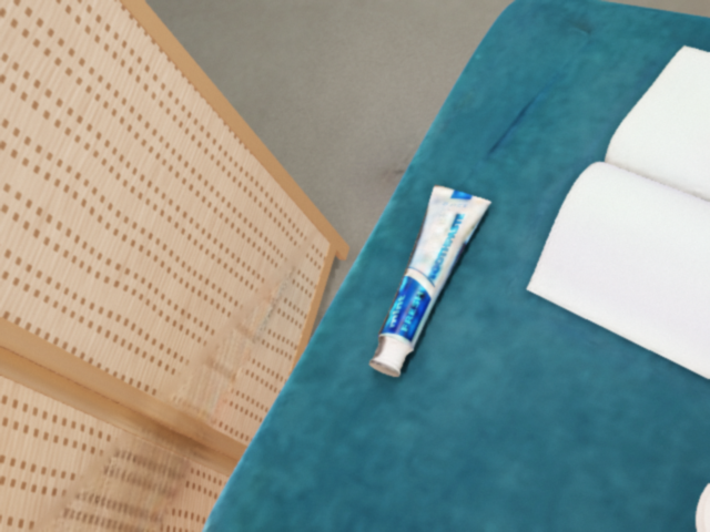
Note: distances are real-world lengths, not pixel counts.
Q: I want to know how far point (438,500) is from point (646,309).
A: ~24.0 cm
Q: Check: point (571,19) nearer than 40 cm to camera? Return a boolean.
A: false
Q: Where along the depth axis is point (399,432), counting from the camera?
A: ~76.9 cm
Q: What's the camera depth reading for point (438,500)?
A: ~73.0 cm
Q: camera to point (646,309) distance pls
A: ~72.7 cm
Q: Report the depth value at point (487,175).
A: ~85.1 cm
